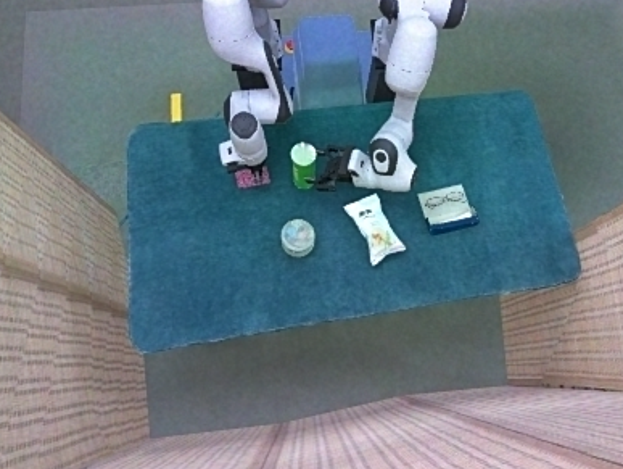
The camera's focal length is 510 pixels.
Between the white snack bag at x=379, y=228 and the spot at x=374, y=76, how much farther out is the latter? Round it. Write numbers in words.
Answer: Thirty-three centimetres
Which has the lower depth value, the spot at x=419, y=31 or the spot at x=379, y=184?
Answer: The spot at x=419, y=31
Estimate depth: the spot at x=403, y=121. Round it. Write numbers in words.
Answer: One hundred thirty-nine centimetres
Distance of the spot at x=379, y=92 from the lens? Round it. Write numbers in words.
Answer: One hundred ninety centimetres
